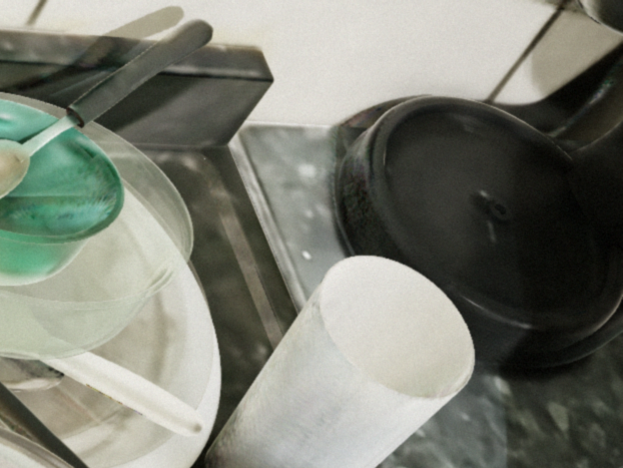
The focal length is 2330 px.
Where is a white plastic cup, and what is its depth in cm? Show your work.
Location: (409, 331)
Opposite edges: (268, 359), (398, 446)
Size in the image = sqrt((398 - 268)^2 + (446 - 359)^2) = 156 px
Actual size ≈ 7.8 cm
Distance from the camera = focal length * actual size / size in the image = 2330 * 7.8 / 156 = 116.5 cm
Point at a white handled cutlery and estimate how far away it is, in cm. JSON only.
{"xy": [159, 412], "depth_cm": 113.8}
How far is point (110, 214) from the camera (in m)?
1.158
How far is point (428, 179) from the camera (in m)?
1.390
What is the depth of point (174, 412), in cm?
114.1
